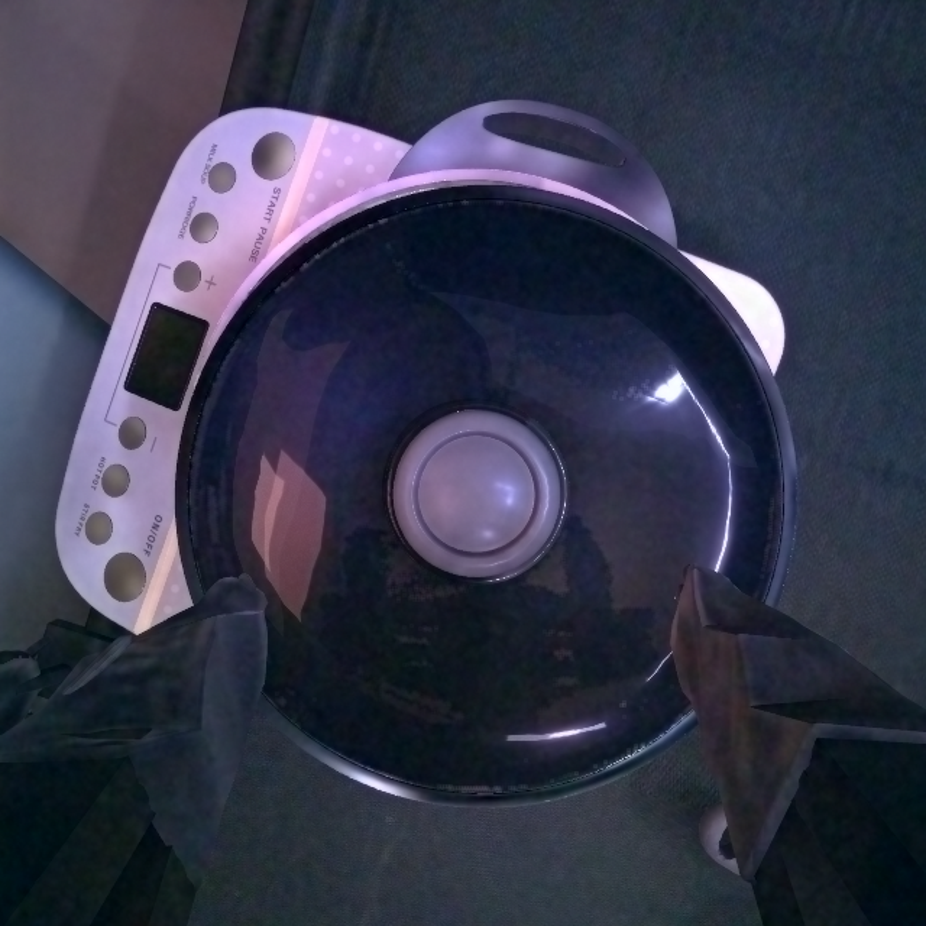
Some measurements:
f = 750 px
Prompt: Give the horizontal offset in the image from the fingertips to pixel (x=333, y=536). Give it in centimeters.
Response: left: 2.5

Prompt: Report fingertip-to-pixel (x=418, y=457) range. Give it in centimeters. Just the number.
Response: 3.4

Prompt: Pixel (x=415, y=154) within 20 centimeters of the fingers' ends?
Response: Yes.

